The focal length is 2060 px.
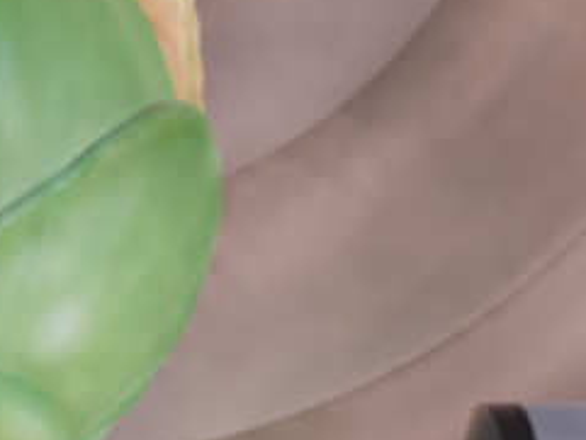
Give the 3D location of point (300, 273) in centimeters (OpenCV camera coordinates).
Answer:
(0.1, 0.4, 17.2)

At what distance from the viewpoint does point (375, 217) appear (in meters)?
0.168

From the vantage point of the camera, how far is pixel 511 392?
0.511 feet

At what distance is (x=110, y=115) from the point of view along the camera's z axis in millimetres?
114

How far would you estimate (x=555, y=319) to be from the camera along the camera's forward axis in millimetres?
154

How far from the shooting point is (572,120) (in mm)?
155

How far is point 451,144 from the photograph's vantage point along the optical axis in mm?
164

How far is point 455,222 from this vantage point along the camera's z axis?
164 mm

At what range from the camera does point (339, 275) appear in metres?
0.170

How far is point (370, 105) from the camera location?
0.545 ft
